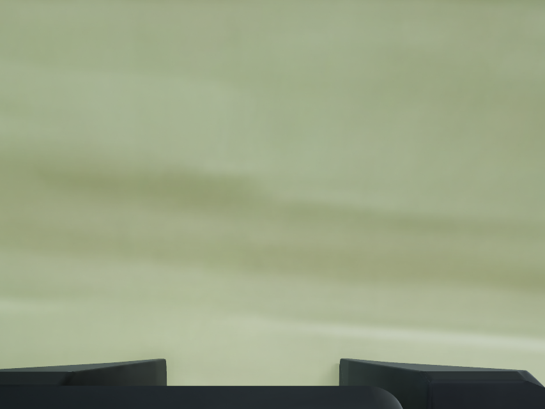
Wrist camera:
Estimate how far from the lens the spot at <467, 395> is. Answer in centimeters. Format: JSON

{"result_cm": 9.1}

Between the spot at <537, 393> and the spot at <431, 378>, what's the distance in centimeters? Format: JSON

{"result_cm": 1.6}

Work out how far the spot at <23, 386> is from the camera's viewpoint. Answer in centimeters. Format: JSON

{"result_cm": 8.7}

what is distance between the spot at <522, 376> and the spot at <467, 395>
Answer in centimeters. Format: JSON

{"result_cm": 1.0}

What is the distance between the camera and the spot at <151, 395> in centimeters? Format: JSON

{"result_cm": 8.6}

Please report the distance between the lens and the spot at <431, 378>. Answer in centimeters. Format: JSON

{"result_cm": 9.1}

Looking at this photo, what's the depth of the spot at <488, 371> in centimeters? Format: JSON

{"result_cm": 9.4}

